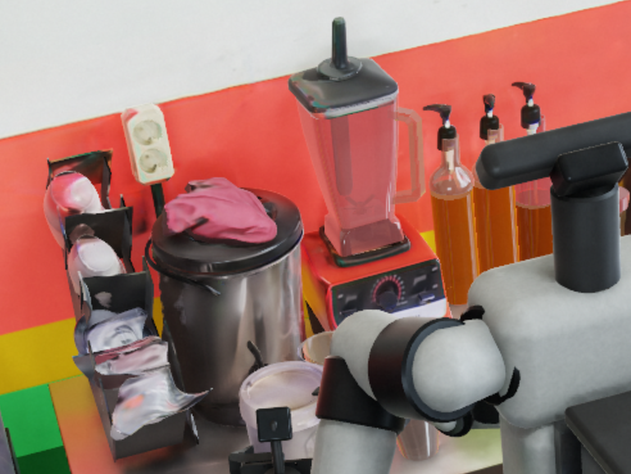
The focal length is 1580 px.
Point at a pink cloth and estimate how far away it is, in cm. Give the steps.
Position in the image: (221, 201)
Opposite edges: (161, 211), (265, 211)
Size in pixels = 265 - 161 = 104 px
Real size ~ 14.6 cm
Distance from the camera = focal length * real size / size in pixels = 1580 * 14.6 / 104 = 221.8 cm
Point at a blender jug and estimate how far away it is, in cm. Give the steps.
Position in the image: (346, 179)
Opposite edges: (317, 178), (423, 154)
Size in pixels = sqrt((423 - 317)**2 + (178 - 154)**2) = 109 px
Real size ~ 16.4 cm
Distance from the camera = focal length * real size / size in pixels = 1580 * 16.4 / 109 = 237.7 cm
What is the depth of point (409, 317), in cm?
146.2
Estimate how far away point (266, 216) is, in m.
2.190
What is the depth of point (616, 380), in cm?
145.2
